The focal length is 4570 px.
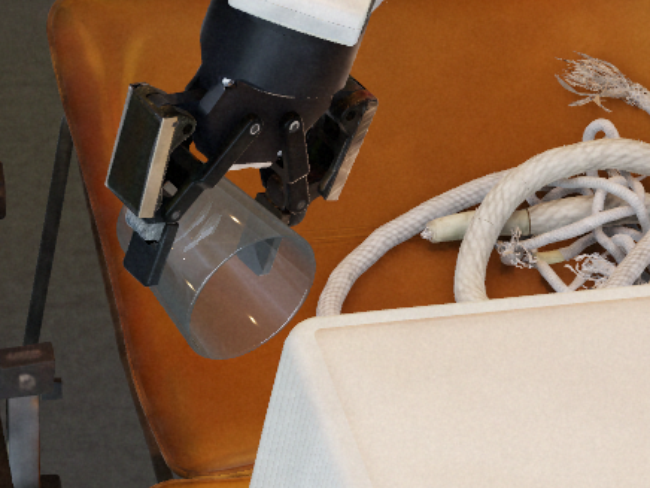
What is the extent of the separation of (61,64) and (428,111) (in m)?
0.228

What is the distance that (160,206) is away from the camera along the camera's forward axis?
7.227 ft

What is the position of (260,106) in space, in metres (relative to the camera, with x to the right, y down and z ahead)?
(-0.031, -0.066, 2.203)

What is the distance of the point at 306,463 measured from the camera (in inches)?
92.26

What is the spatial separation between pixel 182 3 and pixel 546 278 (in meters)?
0.311

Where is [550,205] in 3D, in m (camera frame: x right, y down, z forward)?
(0.135, -0.023, 2.731)

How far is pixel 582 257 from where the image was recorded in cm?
270.7

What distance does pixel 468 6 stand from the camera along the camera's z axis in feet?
9.433

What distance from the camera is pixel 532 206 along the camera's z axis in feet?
8.967

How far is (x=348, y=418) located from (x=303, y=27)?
294 millimetres

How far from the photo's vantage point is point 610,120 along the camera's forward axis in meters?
2.830

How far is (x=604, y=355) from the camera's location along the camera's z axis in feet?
7.832

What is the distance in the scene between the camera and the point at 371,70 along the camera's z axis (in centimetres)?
283.3

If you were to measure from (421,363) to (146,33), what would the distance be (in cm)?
52.0
